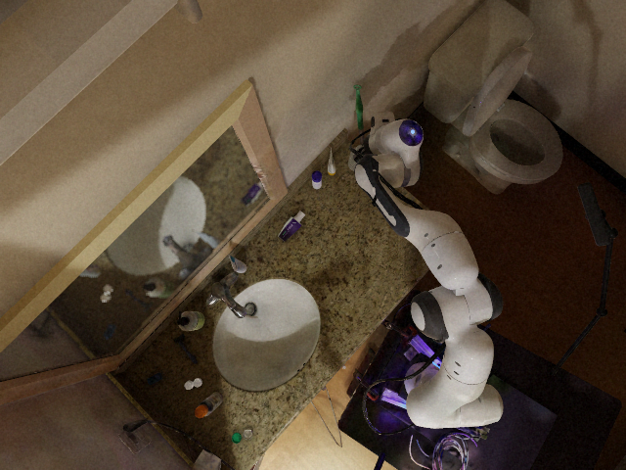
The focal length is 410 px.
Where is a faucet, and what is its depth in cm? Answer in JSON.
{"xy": [212, 302], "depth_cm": 145.3}
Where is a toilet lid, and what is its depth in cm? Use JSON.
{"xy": [513, 71], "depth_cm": 167.1}
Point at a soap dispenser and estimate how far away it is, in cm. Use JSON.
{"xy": [199, 319], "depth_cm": 137.8}
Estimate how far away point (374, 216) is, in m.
1.508
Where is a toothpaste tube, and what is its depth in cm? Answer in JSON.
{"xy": [290, 229], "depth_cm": 149.5}
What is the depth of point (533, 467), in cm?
145.1
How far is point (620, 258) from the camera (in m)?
2.304
